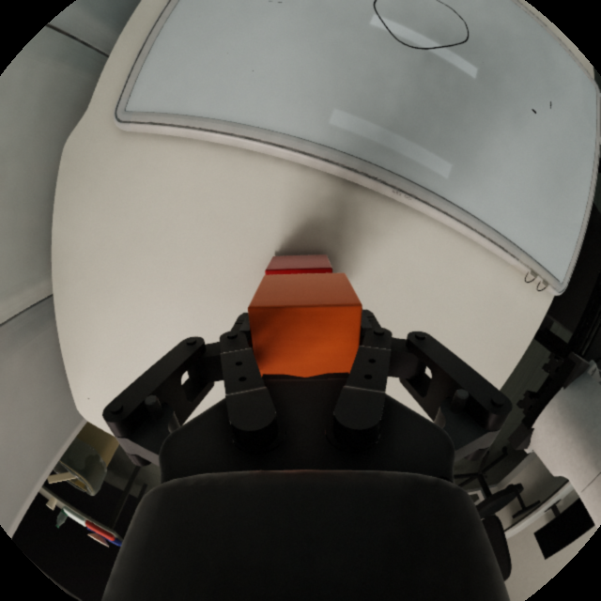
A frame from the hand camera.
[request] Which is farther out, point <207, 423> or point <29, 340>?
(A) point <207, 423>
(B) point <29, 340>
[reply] B
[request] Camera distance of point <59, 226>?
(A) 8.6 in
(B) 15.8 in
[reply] A
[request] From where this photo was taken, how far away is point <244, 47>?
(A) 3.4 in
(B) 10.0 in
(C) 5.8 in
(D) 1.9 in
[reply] C
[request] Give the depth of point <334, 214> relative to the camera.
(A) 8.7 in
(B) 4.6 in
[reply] A
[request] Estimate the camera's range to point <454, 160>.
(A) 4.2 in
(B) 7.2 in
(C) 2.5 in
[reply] B
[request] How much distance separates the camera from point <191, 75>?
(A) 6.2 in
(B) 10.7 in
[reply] A
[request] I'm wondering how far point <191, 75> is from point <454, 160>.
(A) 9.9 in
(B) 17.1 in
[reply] A
